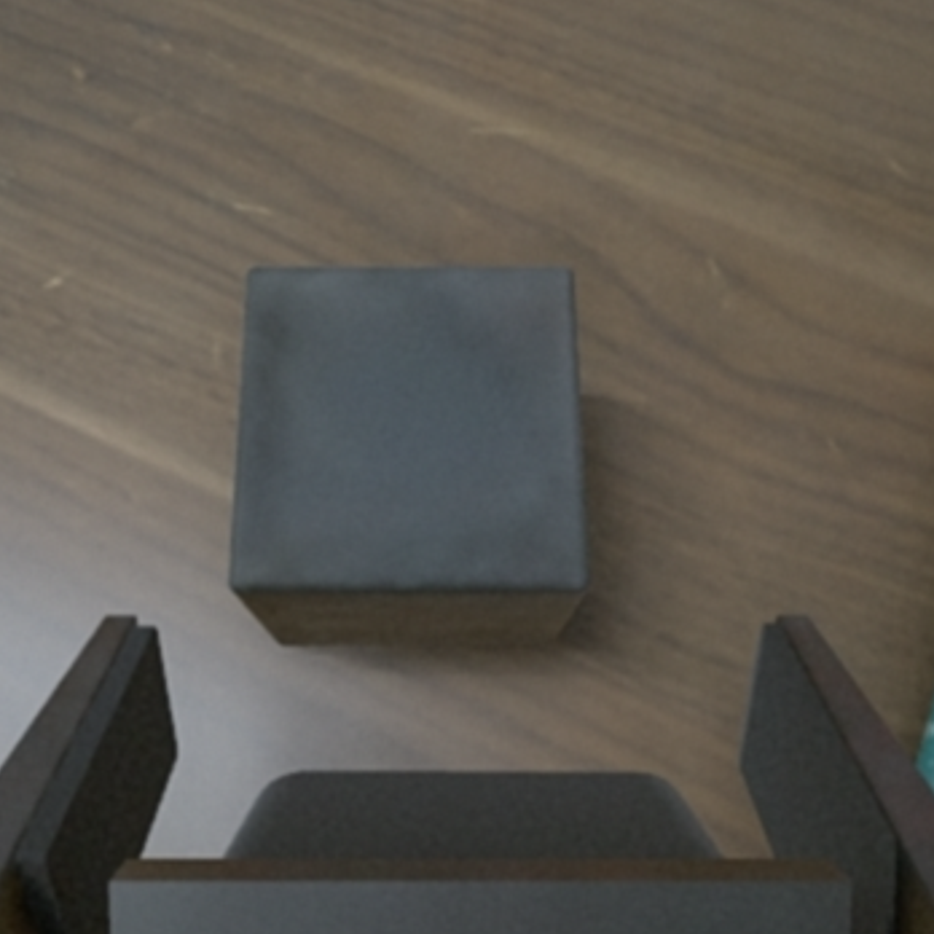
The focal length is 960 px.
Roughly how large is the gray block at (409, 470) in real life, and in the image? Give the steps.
Real size ≈ 6.6 cm
Endpoints: (409, 265), (409, 644)
Apparent size = 644 − 265 = 379 px
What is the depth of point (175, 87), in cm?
22.8
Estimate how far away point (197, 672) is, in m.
0.188
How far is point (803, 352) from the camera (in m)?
0.210
